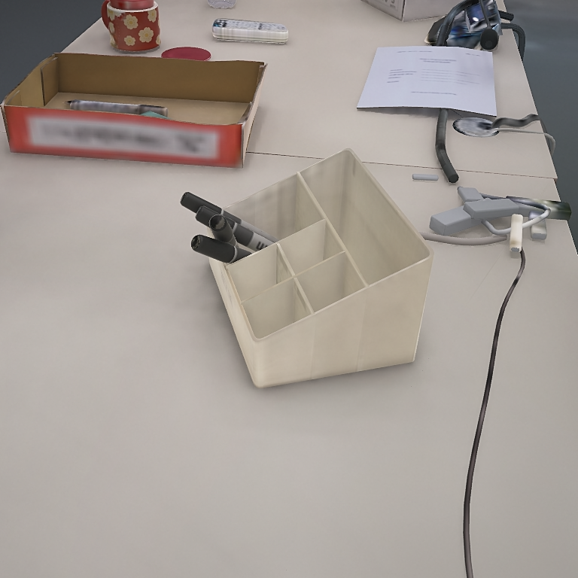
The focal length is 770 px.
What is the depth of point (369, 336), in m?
0.700
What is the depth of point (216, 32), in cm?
149.2
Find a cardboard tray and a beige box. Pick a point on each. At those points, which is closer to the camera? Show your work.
Cardboard tray: pixel (205, 117), depth ≈ 118.7 cm
Beige box: pixel (327, 220), depth ≈ 75.5 cm
Comparison: 75.5 < 118.7
Closer to the camera: beige box
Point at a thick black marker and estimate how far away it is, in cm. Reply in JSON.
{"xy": [217, 223], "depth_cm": 72.6}
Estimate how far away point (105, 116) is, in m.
1.029
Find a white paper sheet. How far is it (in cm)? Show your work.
Pixel: (465, 83)
Edges: (368, 75), (494, 83)
Size in the image = √((494 − 368)² + (83 − 75)²) = 126 px
Physical size ≈ 21.6 cm
Depth = focal length × physical size / size in the image = 770 × 21.6 / 126 = 132.0 cm
